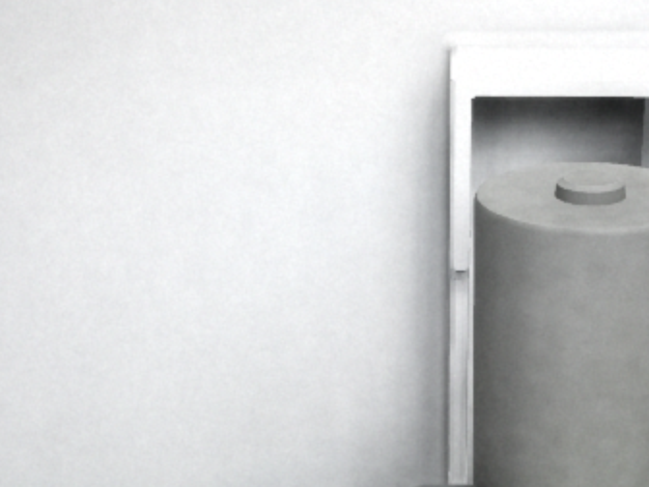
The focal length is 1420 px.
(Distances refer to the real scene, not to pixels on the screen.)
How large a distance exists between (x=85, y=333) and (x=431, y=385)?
32 mm

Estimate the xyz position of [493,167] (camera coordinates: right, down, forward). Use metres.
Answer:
(0.015, -0.007, 0.124)

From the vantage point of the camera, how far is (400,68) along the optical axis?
12.3 centimetres

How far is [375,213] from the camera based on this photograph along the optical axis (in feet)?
0.417

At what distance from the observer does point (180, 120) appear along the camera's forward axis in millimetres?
126

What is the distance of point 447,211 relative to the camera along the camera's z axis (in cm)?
12.6

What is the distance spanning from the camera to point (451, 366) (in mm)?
121

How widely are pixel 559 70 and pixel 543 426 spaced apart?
3.5 cm

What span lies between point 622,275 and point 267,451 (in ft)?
0.202

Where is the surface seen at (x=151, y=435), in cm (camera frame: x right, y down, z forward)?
(-1.6, 1.8, 13.6)

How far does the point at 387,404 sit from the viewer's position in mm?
133

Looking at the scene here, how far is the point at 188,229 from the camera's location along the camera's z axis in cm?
12.9

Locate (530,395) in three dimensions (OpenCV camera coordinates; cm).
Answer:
(1.3, 0.9, 8.5)

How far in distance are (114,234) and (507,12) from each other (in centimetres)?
4.0

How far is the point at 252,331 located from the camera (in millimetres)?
132

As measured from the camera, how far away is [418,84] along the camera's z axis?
123 millimetres

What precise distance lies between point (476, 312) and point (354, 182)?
0.039 meters
